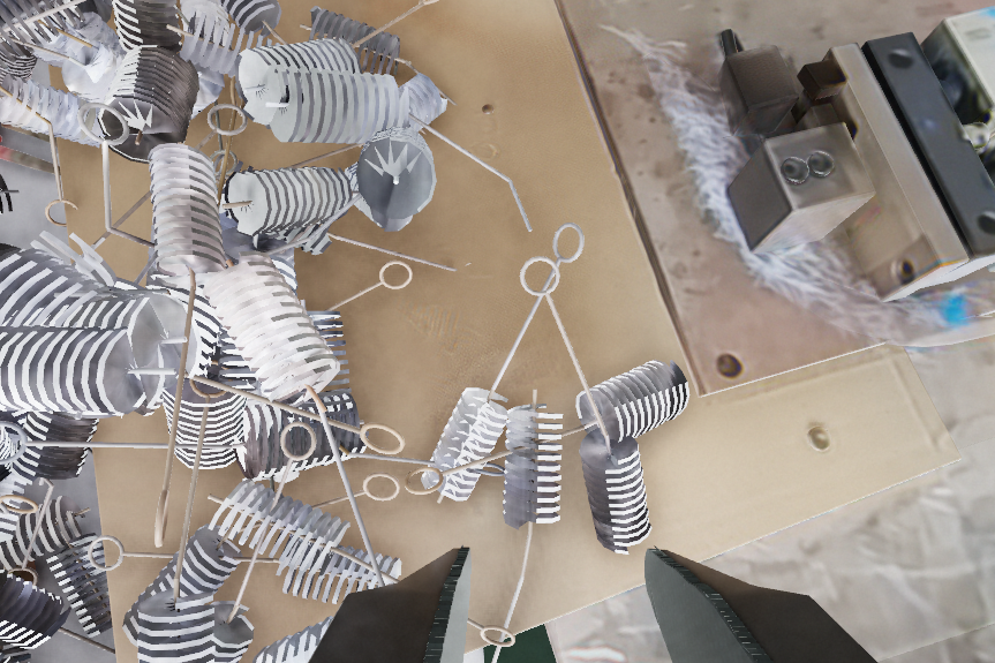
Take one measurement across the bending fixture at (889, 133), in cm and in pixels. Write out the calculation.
Physical size ≈ 9.8 cm
Edges: (843, 45), (965, 275)
Apparent size = √((965 − 843)² + (275 − 45)²) = 260 px
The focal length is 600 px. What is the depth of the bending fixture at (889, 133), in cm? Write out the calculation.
Distance = focal length × physical size ÷ apparent size = 600 × 9.8 ÷ 260 = 22.6 cm
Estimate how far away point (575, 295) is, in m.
0.252
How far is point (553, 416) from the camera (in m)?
0.198
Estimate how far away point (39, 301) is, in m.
0.144
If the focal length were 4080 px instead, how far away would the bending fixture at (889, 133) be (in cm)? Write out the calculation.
Distance = focal length × physical size ÷ apparent size = 4080 × 9.8 ÷ 260 = 153.8 cm
